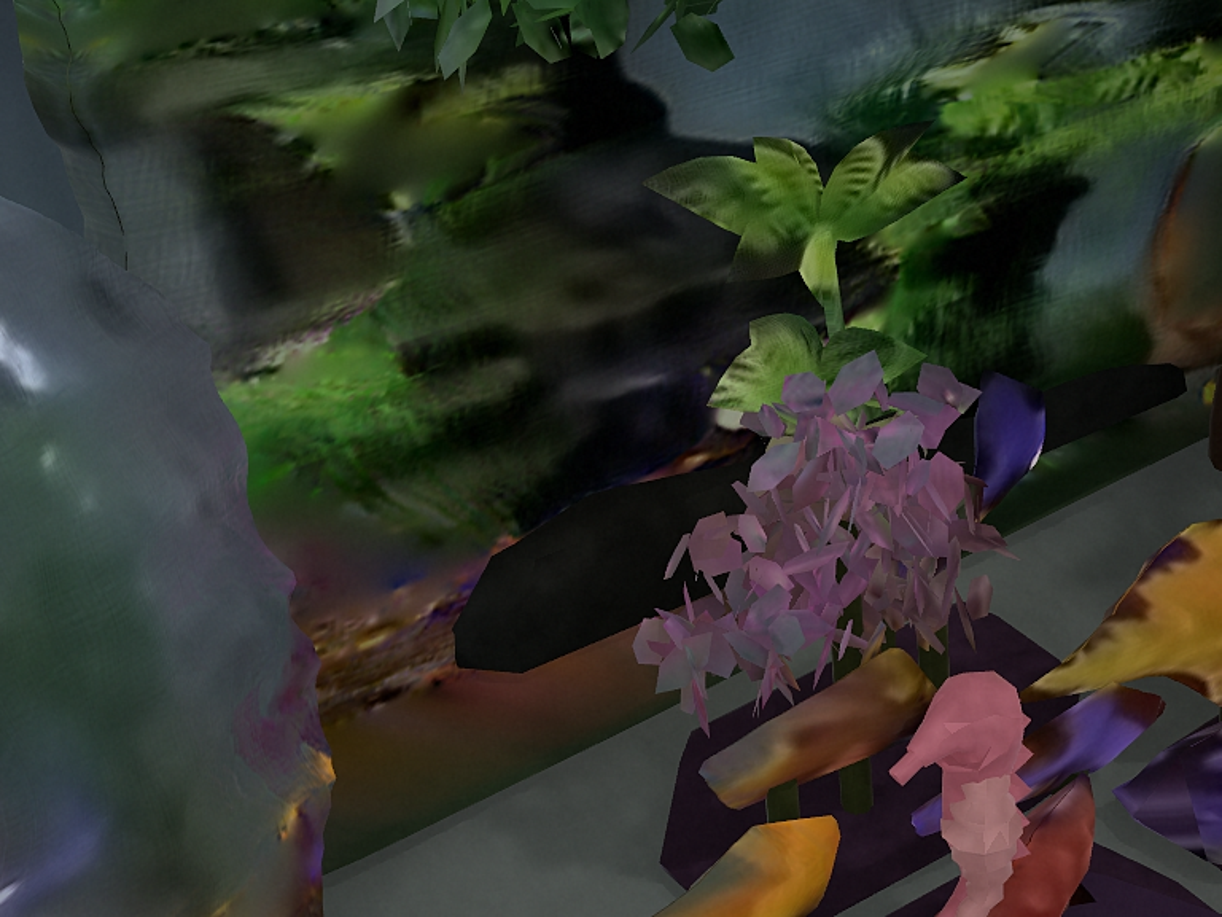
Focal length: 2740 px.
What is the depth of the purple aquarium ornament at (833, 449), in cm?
45.6
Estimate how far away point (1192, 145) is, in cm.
52.2
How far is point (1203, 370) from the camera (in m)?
0.56
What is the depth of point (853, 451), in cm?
41.5
